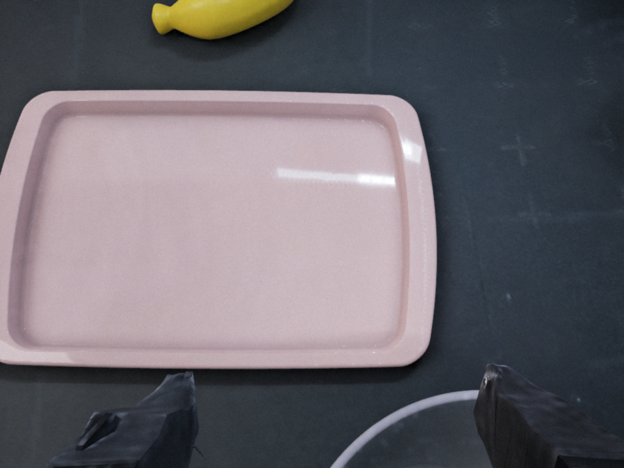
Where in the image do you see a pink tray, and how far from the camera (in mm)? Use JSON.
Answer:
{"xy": [276, 230], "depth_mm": 319}

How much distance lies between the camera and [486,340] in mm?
305

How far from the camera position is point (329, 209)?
0.323m

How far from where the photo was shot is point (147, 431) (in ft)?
0.301

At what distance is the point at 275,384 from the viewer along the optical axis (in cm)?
29.6

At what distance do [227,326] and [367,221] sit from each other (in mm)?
90

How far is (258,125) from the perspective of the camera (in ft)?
1.112

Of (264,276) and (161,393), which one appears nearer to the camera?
(161,393)

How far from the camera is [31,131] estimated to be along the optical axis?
1.063 feet

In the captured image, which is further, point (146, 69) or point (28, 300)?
point (146, 69)

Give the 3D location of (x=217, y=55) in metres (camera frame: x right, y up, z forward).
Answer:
(-0.055, 0.104, 0.357)

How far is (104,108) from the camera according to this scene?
0.335 m

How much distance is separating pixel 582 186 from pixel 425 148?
9.0 centimetres

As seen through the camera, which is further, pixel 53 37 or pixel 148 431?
pixel 53 37

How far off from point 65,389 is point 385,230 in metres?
0.176

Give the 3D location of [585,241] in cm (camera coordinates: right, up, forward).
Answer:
(14.5, -0.4, 32.3)

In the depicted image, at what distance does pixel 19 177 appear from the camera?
316 mm

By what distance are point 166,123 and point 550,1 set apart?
24.3cm
